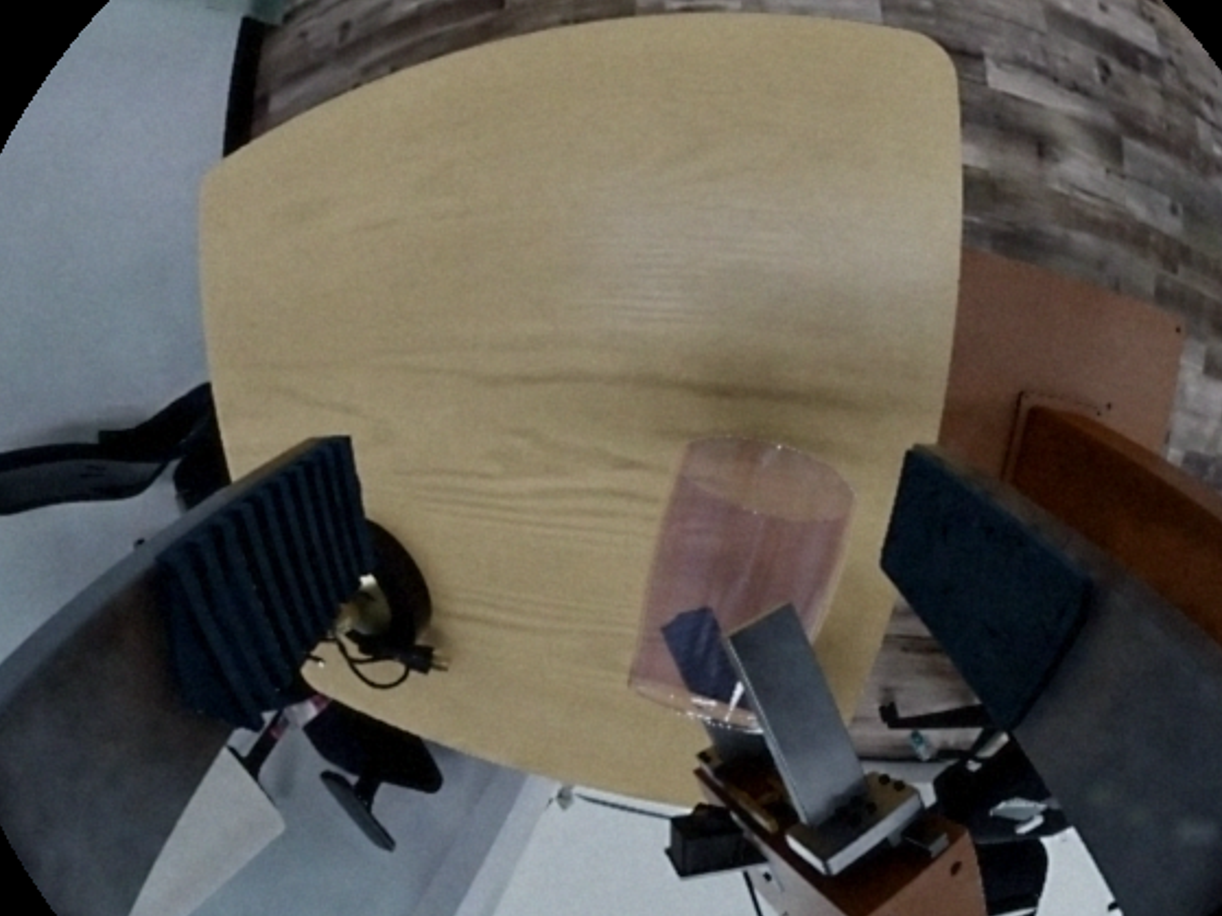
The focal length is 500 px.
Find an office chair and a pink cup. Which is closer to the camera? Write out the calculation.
Office chair: at (149, 444), depth ≈ 66.2 cm
Pink cup: at (748, 525), depth ≈ 15.3 cm
Comparison: 15.3 < 66.2
Closer to the camera: pink cup
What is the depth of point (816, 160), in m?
0.196
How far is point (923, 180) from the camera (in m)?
0.185
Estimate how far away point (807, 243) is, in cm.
21.5
